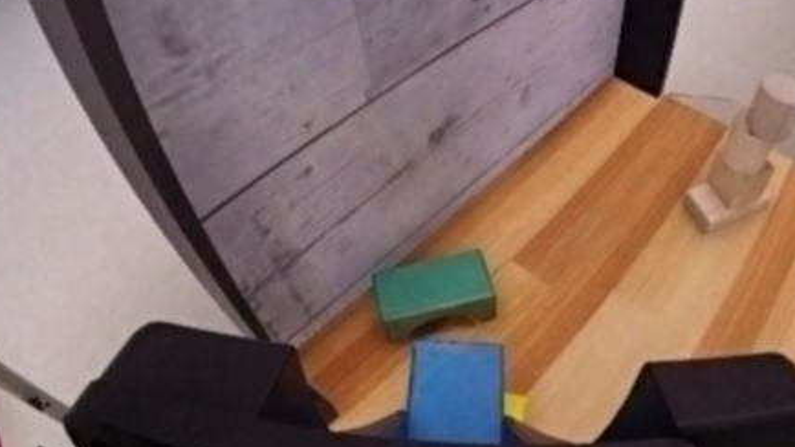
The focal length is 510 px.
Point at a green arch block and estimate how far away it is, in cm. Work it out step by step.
Location: (440, 294)
Opposite edges: (377, 309), (492, 283)
Span in pixels = sqrt((492 - 377)^2 + (309 - 283)^2) = 118 px
Actual span ≈ 6.0 cm
Depth = focal length * actual span / span in pixels = 510 * 6.0 / 118 = 25.9 cm
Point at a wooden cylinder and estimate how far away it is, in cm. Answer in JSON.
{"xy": [772, 121], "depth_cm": 24.7}
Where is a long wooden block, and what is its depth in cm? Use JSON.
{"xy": [707, 220], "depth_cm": 29.5}
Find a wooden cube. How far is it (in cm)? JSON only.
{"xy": [724, 176], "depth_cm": 29.4}
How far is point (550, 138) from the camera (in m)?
0.37
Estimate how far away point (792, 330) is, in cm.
25.1
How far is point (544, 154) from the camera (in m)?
0.36
